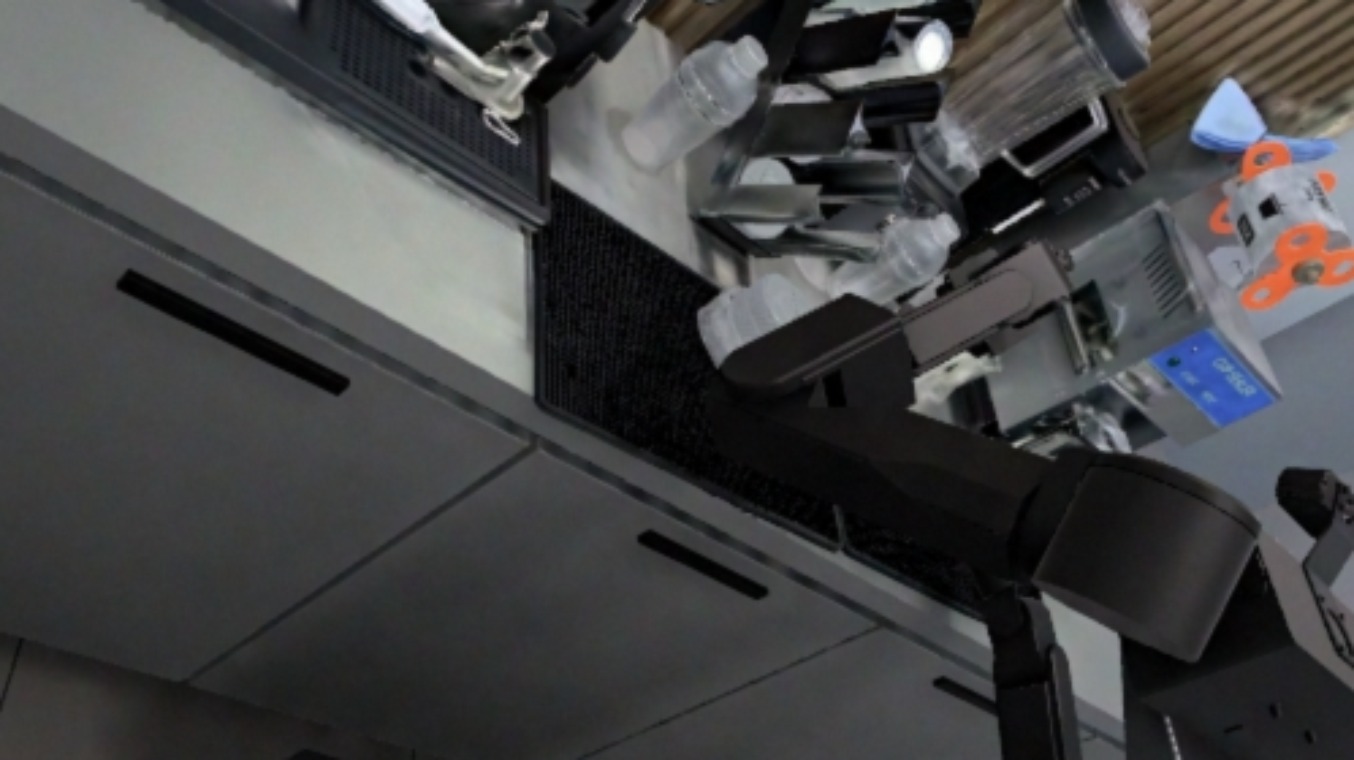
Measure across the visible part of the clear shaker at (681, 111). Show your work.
Physical size ~ 16.9 cm
Edges: (628, 151), (740, 68)
Size in the image = sqrt((740 - 628)**2 + (151 - 68)**2) = 139 px
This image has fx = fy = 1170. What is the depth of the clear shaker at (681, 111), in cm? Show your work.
Depth = focal length * physical size / size in the image = 1170 * 16.9 / 139 = 142.3 cm
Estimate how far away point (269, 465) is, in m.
1.147
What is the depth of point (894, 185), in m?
1.362
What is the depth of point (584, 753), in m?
1.792
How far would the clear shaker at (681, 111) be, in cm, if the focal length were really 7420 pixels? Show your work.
Depth = focal length * physical size / size in the image = 7420 * 16.9 / 139 = 902.1 cm
